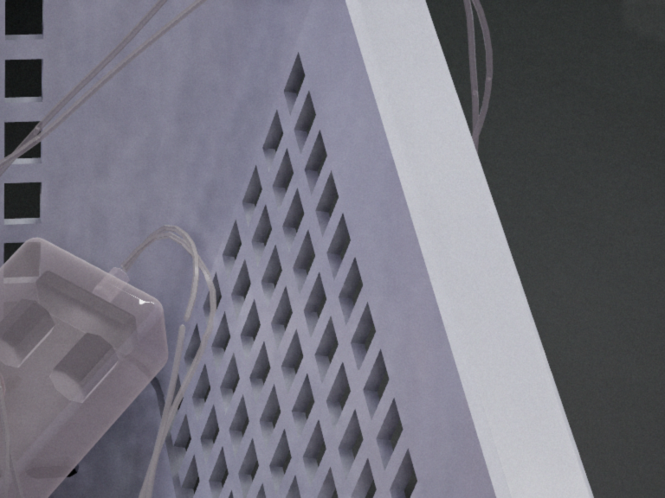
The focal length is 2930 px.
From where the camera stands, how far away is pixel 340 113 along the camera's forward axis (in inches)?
17.73

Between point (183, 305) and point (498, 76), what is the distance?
0.134 metres

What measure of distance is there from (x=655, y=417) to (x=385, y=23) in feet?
0.414

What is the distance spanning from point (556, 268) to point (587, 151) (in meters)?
0.040

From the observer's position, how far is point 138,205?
517mm

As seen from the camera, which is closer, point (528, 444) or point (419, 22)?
point (528, 444)

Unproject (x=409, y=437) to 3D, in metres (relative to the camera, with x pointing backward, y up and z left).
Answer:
(-0.405, -0.026, -0.011)

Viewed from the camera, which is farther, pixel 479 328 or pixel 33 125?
pixel 33 125

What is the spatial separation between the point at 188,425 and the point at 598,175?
0.130 meters

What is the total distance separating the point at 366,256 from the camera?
43.1 centimetres

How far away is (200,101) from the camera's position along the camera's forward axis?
50.3 cm

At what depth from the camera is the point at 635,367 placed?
557 mm

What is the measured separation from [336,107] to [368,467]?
2.45 inches

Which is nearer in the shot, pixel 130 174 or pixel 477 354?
pixel 477 354

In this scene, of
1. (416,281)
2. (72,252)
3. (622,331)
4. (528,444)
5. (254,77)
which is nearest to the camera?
(528,444)

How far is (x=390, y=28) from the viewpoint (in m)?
0.452

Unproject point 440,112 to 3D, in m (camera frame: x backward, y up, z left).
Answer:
(-0.436, 0.020, -0.016)

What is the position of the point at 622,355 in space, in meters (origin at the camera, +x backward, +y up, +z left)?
(-0.559, -0.020, -0.055)

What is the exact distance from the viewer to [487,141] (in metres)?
0.607

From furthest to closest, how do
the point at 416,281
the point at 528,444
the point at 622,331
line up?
the point at 622,331
the point at 416,281
the point at 528,444

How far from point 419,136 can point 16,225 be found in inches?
4.42

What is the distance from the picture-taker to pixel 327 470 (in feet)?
1.428

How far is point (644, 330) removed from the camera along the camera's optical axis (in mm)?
565
